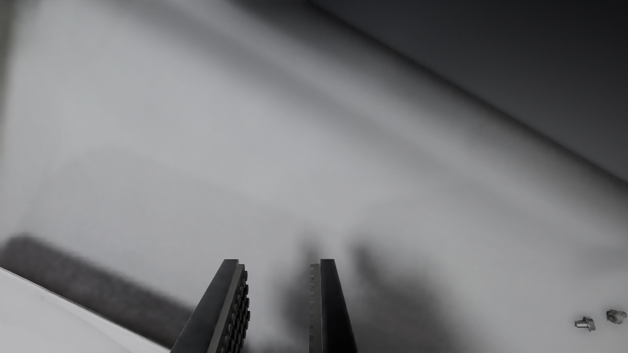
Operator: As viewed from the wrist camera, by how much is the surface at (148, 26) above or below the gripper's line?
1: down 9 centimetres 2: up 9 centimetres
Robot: 2: up 9 centimetres
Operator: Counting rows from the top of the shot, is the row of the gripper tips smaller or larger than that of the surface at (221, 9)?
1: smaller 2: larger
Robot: 2: larger
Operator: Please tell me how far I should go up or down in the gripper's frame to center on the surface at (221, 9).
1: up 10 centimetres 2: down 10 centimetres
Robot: 1: up 10 centimetres
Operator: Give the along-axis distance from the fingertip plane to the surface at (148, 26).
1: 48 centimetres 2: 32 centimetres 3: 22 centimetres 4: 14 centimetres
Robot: 4: 14 centimetres
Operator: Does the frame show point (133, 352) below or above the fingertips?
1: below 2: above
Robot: 1: below
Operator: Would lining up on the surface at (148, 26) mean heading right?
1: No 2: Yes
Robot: 1: No
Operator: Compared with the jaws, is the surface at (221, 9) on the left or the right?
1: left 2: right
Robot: 1: left
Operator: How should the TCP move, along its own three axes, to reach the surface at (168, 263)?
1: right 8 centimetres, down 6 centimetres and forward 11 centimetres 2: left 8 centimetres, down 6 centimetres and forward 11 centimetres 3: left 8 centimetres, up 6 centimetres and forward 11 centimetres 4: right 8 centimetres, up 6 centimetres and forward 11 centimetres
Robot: 2: left 8 centimetres, down 6 centimetres and forward 11 centimetres
